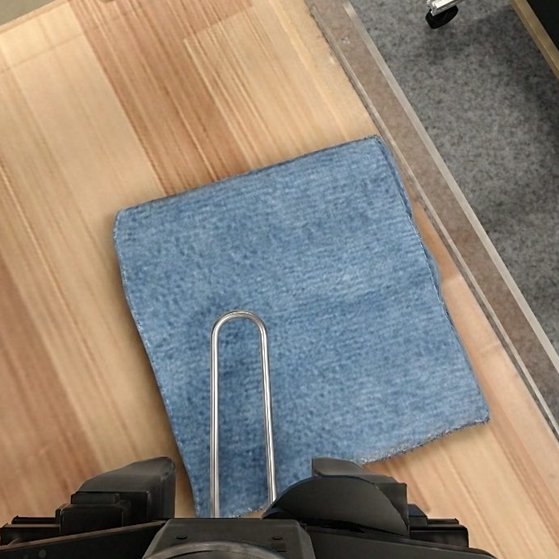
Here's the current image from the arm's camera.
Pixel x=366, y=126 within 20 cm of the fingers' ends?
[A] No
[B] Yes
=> [B]
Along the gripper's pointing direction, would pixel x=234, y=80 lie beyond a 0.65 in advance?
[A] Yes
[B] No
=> [A]
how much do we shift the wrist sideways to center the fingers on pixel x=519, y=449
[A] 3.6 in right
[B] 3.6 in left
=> [A]
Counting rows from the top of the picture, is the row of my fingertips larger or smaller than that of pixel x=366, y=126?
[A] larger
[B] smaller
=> [A]
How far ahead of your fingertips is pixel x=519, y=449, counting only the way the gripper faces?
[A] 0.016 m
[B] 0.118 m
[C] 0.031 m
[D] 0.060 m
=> [C]
